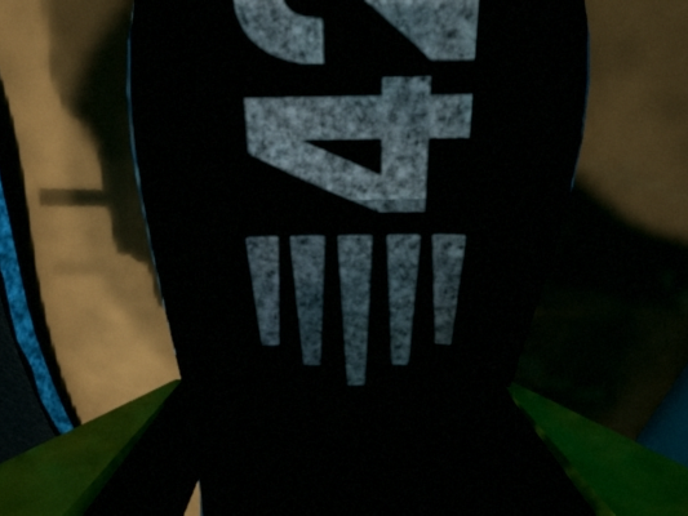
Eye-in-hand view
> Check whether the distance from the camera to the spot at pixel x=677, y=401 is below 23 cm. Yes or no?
yes
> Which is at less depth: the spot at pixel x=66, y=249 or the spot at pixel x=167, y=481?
the spot at pixel x=167, y=481
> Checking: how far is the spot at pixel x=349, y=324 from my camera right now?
about 7 cm
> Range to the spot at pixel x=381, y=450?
about 8 cm
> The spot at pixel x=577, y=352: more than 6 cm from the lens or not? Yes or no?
yes
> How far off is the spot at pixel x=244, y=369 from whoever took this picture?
about 7 cm
